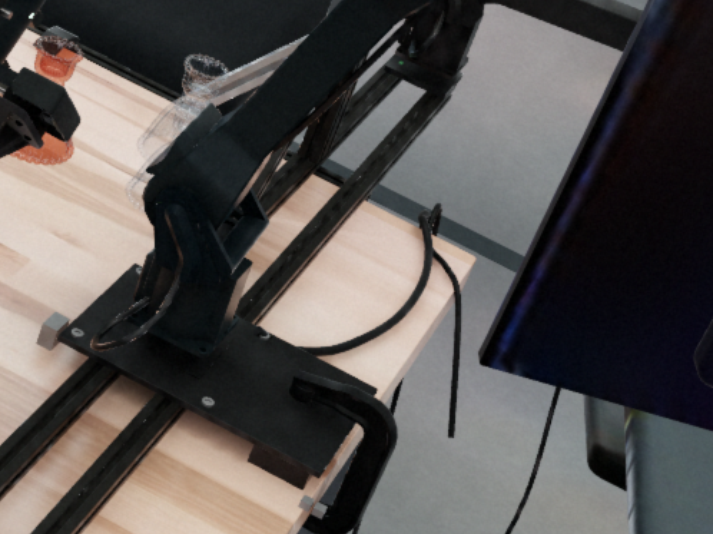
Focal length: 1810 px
pixel [414, 56] depth (from camera)	1.77 metres
pixel [264, 183] depth (from camera)	1.44 metres
pixel [211, 297] depth (from camera)	1.26 metres
pixel [26, 403] depth (from camera)	1.23 metres
pixel [639, 148] depth (from camera)	0.88 metres
pixel [129, 458] depth (from camera)	1.19 metres
estimated depth of pixel [259, 460]	1.26 metres
3D dist pixel [639, 148] to pixel [414, 56]	0.90 metres
